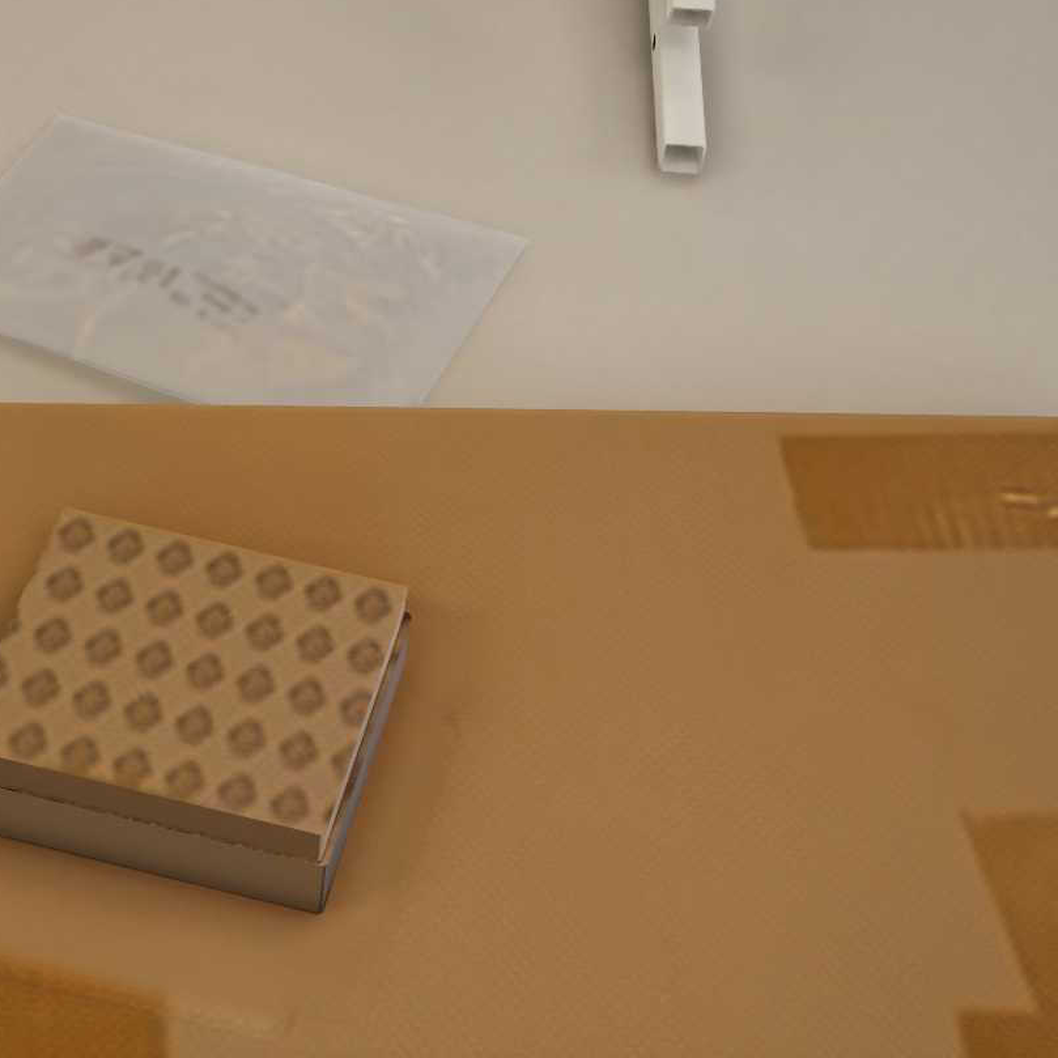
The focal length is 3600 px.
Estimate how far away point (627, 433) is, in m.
1.155
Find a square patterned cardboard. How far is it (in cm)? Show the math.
Pixel: (236, 708)
Opposite edges: (2, 637), (368, 726)
Span in pixels = √((368 - 2)² + (726 - 637)²) = 377 px
Physical span ≈ 10.7 cm
Distance = focal length × physical span / span in pixels = 3600 × 10.7 / 377 = 102.2 cm
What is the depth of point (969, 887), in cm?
102.7
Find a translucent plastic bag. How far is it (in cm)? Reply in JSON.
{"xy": [88, 246], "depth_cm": 121.2}
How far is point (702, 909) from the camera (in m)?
1.011
